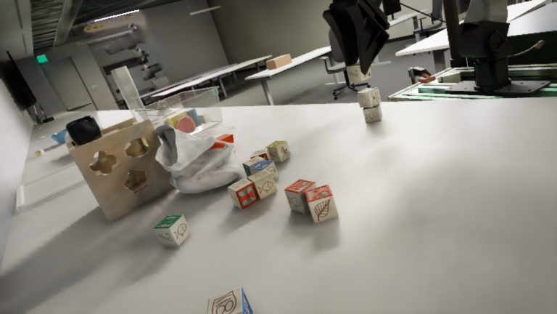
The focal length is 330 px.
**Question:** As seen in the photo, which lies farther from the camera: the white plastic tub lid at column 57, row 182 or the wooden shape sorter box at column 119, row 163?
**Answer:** I think the white plastic tub lid.

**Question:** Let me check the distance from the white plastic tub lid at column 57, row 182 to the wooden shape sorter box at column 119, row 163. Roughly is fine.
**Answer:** Just about 23in.

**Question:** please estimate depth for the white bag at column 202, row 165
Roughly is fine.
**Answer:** 23in, roughly.

